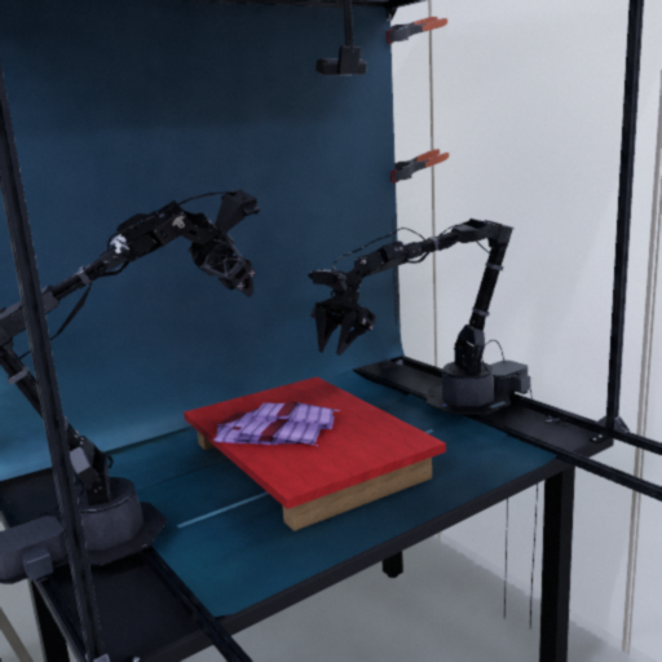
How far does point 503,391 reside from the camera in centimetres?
182.9

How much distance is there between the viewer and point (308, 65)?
1.830m

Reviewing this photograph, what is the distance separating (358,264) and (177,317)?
468 millimetres

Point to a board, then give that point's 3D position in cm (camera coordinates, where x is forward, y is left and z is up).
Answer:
[385, 442], at (148.3, -11.3, -23.0)

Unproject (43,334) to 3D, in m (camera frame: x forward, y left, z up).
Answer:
(0.847, 0.338, -0.004)

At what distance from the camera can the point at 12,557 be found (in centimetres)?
117.6

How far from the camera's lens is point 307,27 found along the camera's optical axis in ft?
5.926

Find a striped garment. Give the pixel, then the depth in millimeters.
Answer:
(282, 418), 1555 millimeters

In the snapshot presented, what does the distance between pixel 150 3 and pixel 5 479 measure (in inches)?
42.55

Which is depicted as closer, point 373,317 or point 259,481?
point 259,481

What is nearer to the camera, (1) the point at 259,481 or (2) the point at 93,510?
(2) the point at 93,510

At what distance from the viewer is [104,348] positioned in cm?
165.9

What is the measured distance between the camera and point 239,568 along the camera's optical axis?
123.3cm

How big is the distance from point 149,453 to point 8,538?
496 mm

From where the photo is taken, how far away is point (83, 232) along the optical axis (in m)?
1.581

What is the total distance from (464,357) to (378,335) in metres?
0.433

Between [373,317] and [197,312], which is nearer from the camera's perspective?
[373,317]

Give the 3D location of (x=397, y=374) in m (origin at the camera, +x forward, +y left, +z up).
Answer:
(2.111, -0.195, -0.127)

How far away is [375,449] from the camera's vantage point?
1457 millimetres
